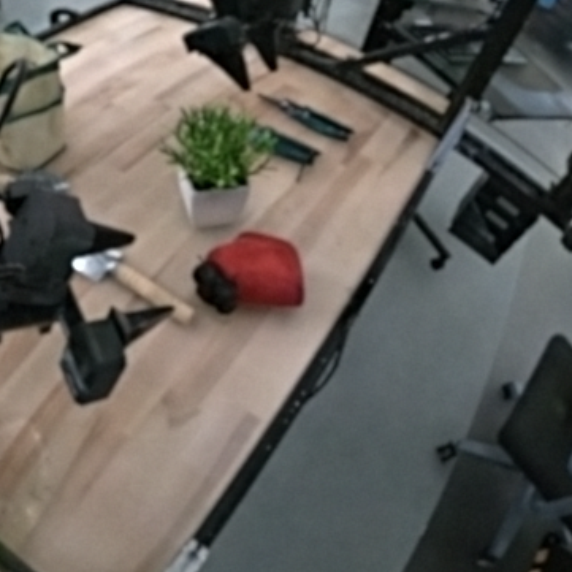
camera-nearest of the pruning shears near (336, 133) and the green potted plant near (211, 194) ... green potted plant
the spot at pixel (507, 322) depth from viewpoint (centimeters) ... 178
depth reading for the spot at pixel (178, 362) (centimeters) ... 41
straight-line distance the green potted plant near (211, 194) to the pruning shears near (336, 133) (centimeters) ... 28
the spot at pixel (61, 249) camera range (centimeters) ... 24
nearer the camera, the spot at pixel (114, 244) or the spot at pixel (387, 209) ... spot at pixel (114, 244)
